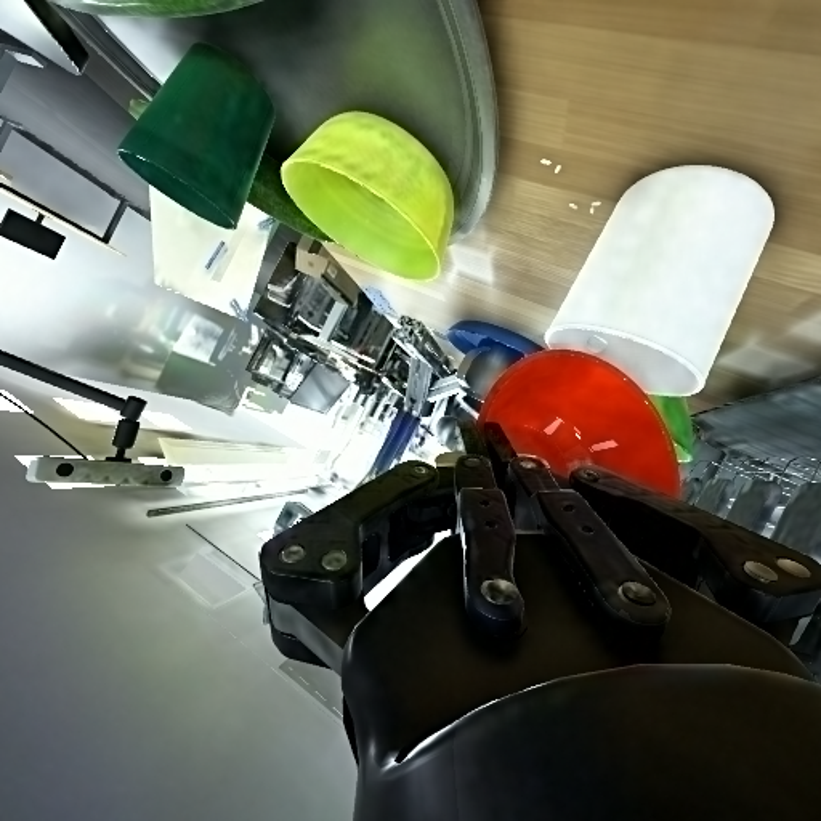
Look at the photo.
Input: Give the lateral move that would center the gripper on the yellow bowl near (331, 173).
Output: 90 millimeters left.
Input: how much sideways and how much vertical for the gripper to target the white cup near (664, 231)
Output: 75 millimeters right and 87 millimeters up.
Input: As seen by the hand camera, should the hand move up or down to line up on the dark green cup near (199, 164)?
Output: Up.
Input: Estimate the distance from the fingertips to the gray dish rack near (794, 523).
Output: 230 millimeters.
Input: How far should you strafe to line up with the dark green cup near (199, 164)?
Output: 158 millimeters left.
